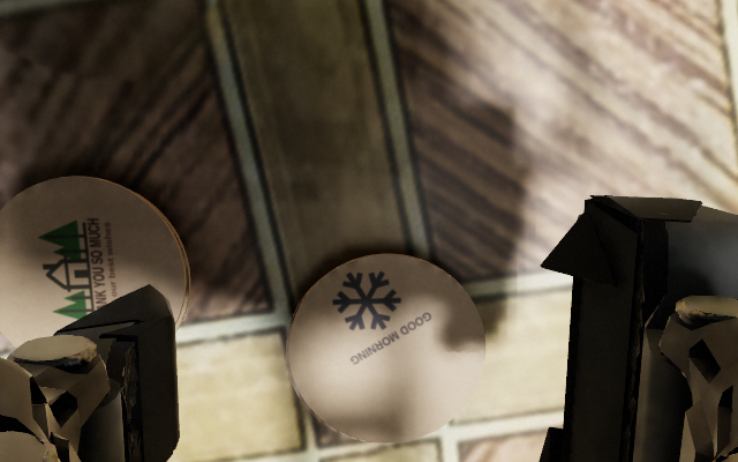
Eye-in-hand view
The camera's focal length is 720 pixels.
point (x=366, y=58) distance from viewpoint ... 7 inches.
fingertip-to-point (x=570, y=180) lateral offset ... Right by 2 inches.
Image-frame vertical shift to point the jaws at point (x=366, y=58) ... Up.
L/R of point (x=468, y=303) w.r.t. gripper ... Right.
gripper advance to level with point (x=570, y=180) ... 3 inches.
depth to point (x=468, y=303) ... 8 inches.
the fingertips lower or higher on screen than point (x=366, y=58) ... Lower.
